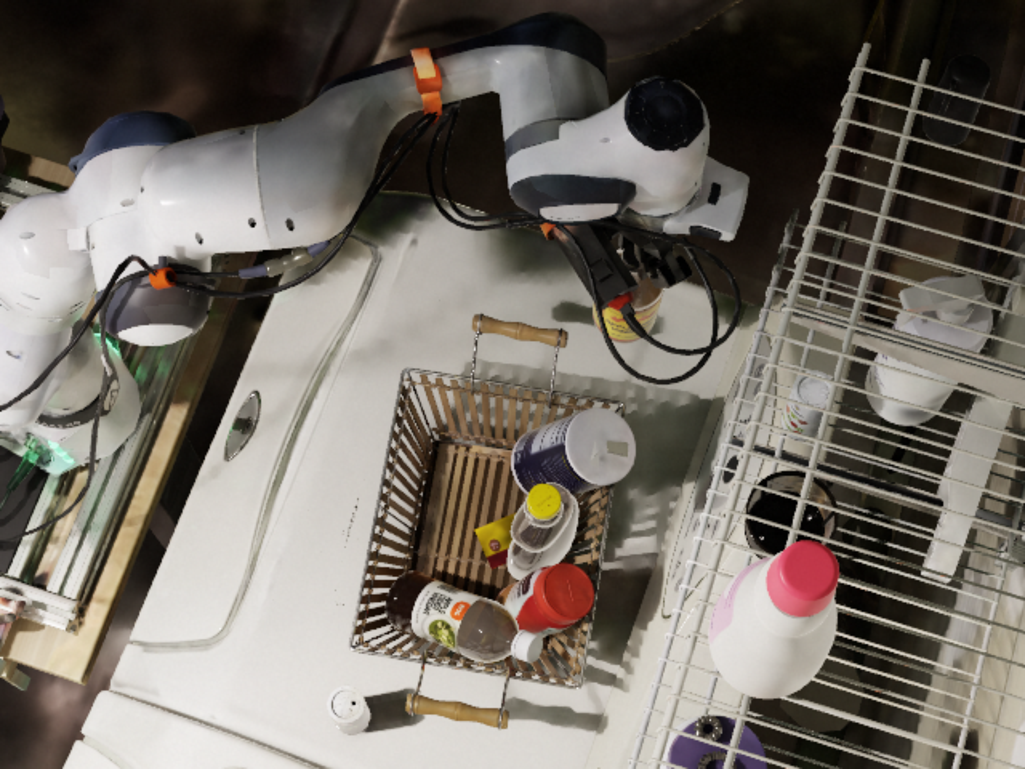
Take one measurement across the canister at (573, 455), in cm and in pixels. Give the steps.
Physical size ≈ 8.3 cm
Edges: (562, 418), (584, 491)
Size in the image = √((584 − 562)² + (491 − 418)²) = 76 px
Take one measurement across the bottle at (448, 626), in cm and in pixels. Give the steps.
Physical size ≈ 6.3 cm
Edges: (441, 645), (462, 591)
Size in the image = √((462 − 441)² + (645 − 591)²) = 58 px
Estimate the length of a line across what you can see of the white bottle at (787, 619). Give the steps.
Physical size ≈ 9.6 cm
Edges: (711, 616), (837, 621)
Size in the image = √((837 − 711)² + (621 − 616)²) = 126 px
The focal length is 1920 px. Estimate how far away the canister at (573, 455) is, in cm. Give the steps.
Depth = focal length × physical size / size in the image = 1920 × 8.3 / 76 = 209.7 cm
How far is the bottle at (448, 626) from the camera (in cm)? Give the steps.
Depth = focal length × physical size / size in the image = 1920 × 6.3 / 58 = 208.6 cm
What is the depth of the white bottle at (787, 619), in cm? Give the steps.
Depth = focal length × physical size / size in the image = 1920 × 9.6 / 126 = 146.3 cm
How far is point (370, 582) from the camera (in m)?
2.095
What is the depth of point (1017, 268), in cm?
257.8
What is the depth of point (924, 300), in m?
1.673
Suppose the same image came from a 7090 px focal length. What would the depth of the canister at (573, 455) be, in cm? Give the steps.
Depth = focal length × physical size / size in the image = 7090 × 8.3 / 76 = 774.3 cm
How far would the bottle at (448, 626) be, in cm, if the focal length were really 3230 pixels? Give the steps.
Depth = focal length × physical size / size in the image = 3230 × 6.3 / 58 = 350.8 cm
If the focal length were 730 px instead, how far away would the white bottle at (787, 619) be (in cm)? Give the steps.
Depth = focal length × physical size / size in the image = 730 × 9.6 / 126 = 55.6 cm
